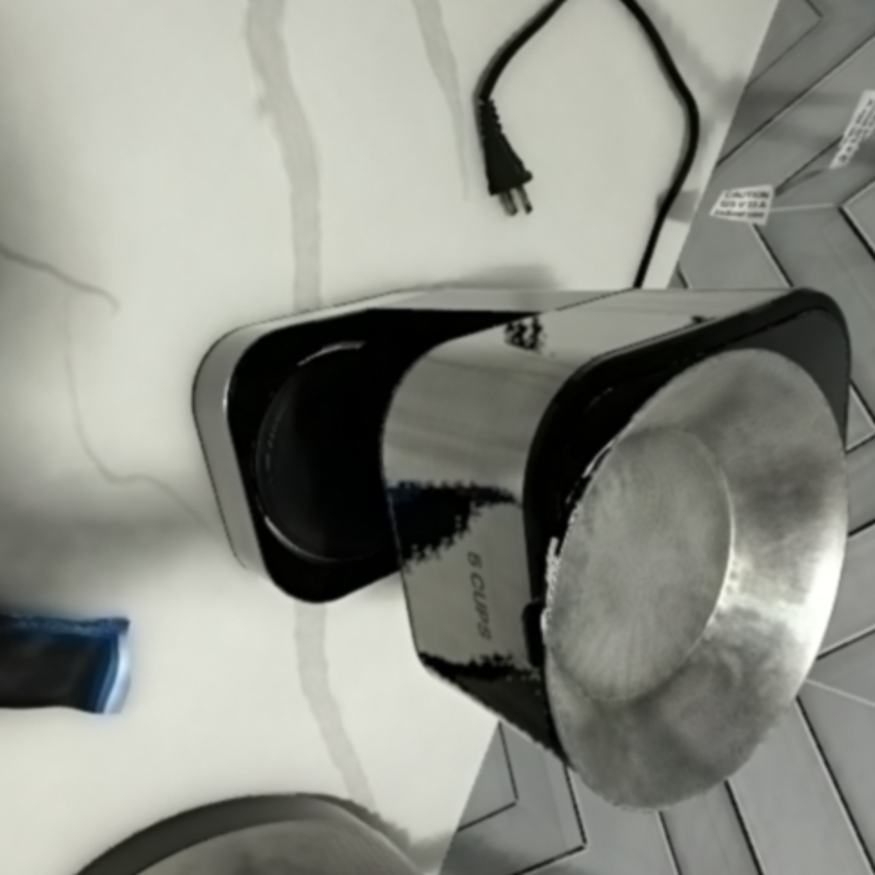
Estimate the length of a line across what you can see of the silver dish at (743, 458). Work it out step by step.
Actual size ≈ 13.3 cm
Edge pixels: (615, 805), (767, 350)
Size in the image = sqrt((767 - 615)^2 + (805 - 350)^2) = 480 px
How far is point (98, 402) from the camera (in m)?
0.387
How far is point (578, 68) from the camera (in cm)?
51.8
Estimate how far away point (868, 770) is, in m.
0.433
